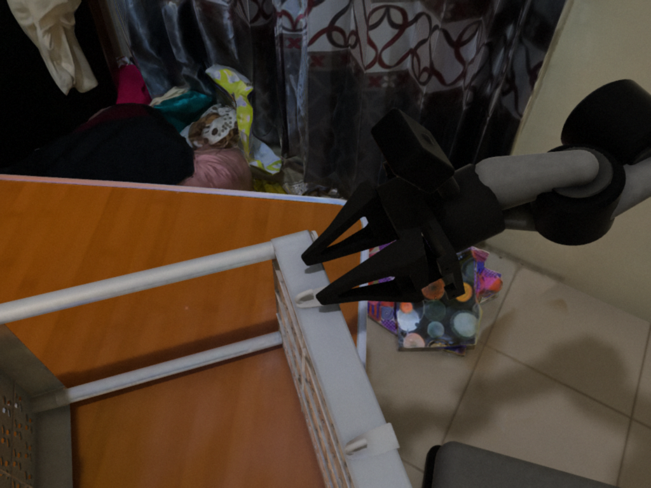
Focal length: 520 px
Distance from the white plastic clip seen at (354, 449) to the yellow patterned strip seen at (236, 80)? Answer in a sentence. The distance is about 1.439 m.
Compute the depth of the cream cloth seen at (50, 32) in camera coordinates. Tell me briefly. Maybe 1.373 m.
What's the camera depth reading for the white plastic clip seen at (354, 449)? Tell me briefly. Around 0.336 m.
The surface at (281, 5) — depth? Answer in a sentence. Its depth is about 1.307 m.
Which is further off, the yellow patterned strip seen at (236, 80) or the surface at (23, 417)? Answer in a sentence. The yellow patterned strip seen at (236, 80) is further away.
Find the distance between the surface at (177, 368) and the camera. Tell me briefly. 0.554 m.
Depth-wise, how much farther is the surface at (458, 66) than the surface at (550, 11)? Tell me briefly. By about 0.193 m.
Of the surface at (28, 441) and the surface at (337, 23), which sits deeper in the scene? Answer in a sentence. The surface at (337, 23) is deeper.
